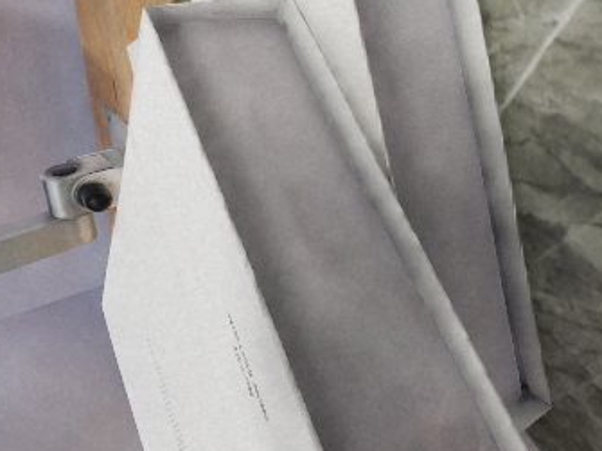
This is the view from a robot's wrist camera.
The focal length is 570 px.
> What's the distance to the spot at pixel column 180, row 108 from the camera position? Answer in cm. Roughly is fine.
13
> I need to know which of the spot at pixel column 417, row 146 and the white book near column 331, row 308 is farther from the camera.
spot at pixel column 417, row 146
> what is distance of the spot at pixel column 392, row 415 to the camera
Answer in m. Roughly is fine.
0.12
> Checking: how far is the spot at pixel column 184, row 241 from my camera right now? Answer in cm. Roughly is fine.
16
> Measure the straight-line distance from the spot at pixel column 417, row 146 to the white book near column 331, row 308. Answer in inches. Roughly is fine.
2
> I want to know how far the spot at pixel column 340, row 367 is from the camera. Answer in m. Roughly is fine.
0.12
